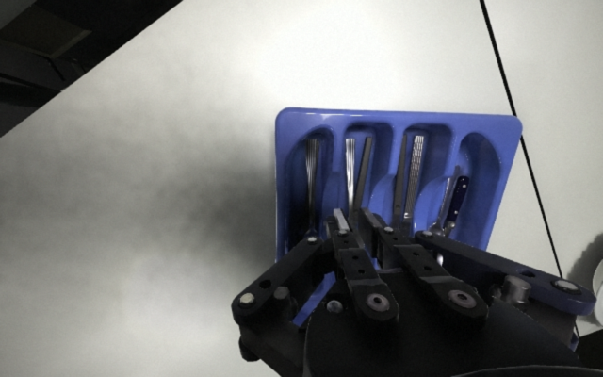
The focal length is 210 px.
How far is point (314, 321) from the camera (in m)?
0.067
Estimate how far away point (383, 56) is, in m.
0.258
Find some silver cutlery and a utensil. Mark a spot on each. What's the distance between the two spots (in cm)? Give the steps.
Silver cutlery: pixel (312, 168), depth ≈ 28.0 cm
Utensil: pixel (366, 155), depth ≈ 27.7 cm
Gap across the image ≈ 7.5 cm
Depth gap = 28.0 - 27.7 = 0.3 cm
Distance = √(gap across the image² + depth gap²) = √(7.5² + 0.3²) = 7.5 cm
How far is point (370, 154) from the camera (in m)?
0.287
